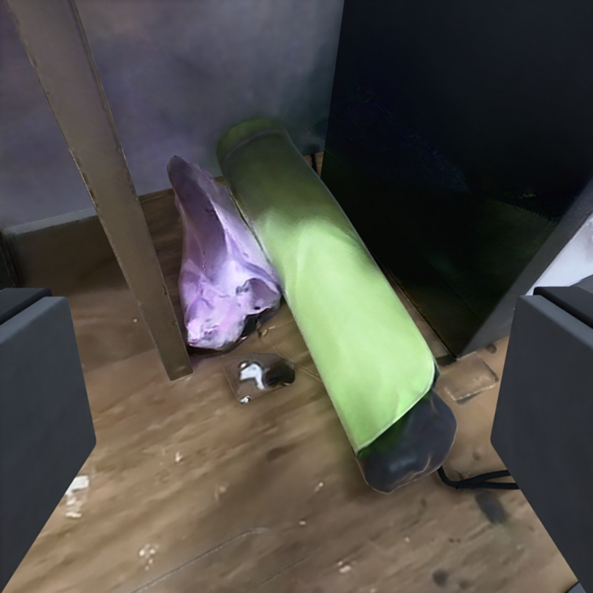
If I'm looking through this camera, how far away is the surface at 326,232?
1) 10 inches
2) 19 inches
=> 1)
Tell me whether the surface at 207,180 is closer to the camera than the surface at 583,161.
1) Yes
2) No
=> 2)
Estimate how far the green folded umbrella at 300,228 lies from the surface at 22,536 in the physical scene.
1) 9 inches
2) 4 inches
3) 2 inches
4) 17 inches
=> 1)
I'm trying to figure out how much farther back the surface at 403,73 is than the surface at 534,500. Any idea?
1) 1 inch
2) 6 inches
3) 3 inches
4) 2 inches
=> 2)
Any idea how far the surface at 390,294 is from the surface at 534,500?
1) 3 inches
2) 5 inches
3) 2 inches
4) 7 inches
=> 4)
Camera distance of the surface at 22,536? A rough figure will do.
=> 2 inches
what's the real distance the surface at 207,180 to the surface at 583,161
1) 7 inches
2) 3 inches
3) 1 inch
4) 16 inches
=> 1)
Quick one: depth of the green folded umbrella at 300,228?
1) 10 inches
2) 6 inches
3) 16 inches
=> 1)
